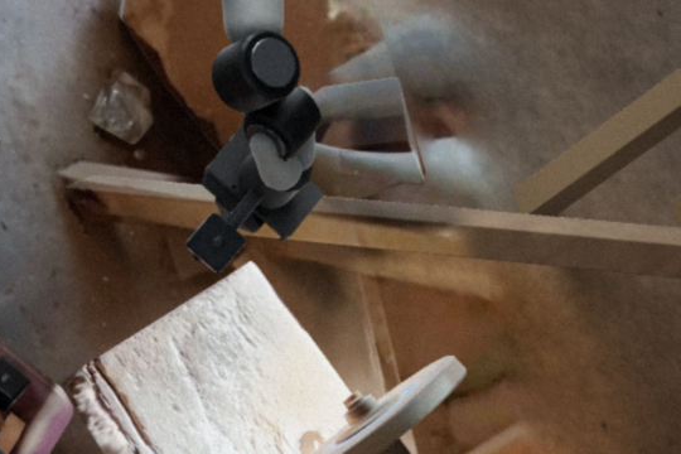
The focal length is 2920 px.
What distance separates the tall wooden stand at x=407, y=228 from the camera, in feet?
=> 10 ft
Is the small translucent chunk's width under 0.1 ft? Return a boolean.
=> false
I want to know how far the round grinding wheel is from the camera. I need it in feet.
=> 9 ft
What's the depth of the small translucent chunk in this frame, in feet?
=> 11 ft
